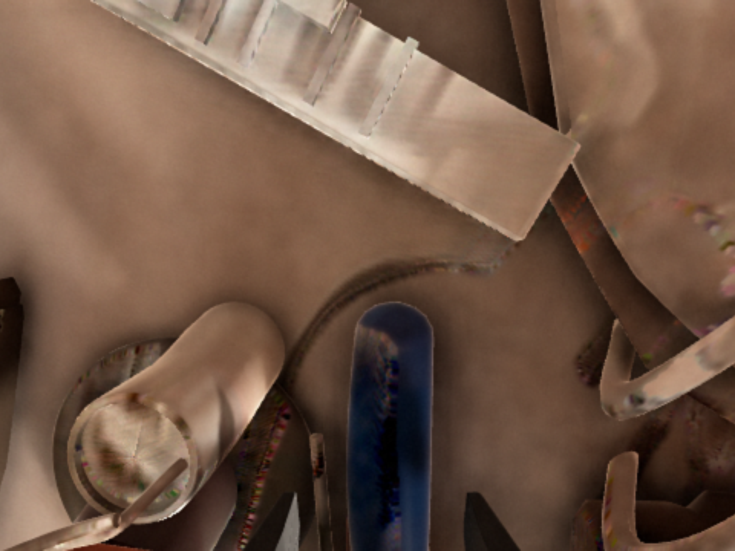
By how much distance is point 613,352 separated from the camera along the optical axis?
4.96 inches

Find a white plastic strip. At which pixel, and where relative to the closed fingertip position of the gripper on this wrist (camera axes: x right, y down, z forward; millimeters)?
[438,149], offset (10, -82, -30)

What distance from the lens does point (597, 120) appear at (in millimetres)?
102

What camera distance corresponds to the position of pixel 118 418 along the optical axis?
0.351 ft

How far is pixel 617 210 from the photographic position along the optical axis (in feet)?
0.348

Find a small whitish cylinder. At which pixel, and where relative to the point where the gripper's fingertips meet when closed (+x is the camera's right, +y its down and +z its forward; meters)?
(164,466), offset (-0.045, -0.019, -0.021)

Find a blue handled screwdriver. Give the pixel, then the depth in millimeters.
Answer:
(403, 360), 128 millimeters

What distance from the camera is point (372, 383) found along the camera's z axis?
13.0 centimetres

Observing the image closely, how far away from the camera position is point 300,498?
157mm

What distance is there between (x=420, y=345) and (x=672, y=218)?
0.062 metres

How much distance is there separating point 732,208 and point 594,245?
0.029m

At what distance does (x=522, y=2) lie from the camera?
11.4 centimetres

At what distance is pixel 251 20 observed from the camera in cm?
9.8

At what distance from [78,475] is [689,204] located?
134 mm

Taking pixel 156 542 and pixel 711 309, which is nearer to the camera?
pixel 711 309

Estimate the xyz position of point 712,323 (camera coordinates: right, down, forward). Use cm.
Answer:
(7.2, 1.0, 10.6)

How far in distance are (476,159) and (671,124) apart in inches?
1.41

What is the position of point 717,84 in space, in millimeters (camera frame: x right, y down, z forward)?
(61, -33, 88)

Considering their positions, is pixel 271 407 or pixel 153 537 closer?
pixel 153 537

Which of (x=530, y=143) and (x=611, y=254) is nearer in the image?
(x=530, y=143)
